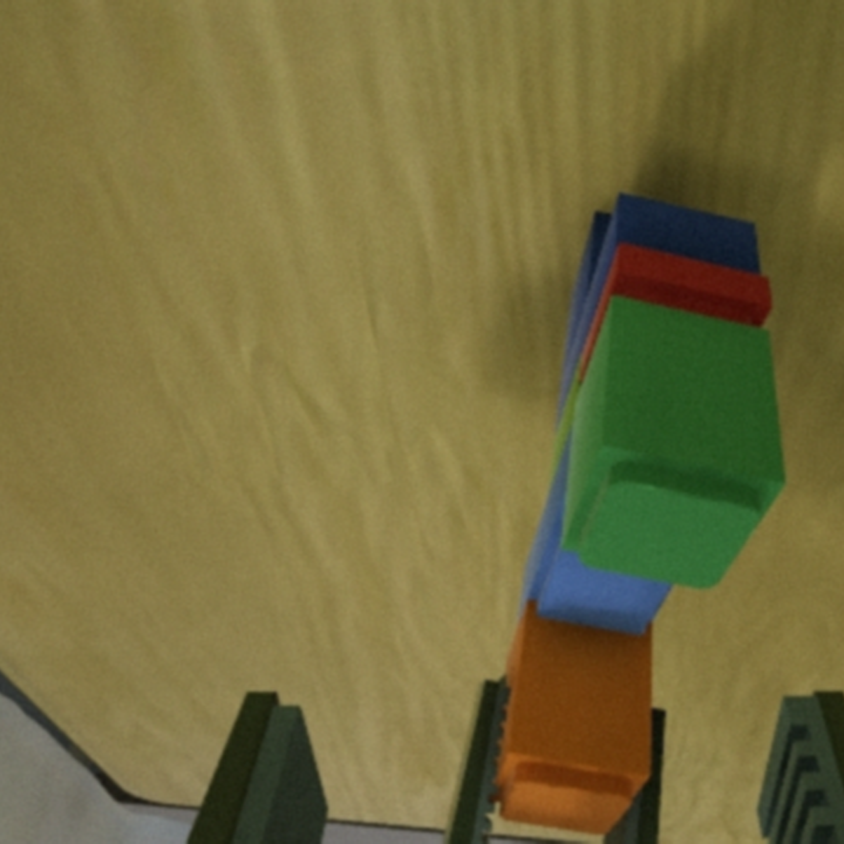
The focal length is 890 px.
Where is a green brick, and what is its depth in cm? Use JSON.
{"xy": [681, 495], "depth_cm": 14.6}
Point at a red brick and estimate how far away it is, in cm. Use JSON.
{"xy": [662, 277], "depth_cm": 17.4}
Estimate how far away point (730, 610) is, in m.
0.397
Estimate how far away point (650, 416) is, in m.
0.152
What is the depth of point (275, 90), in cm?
22.9
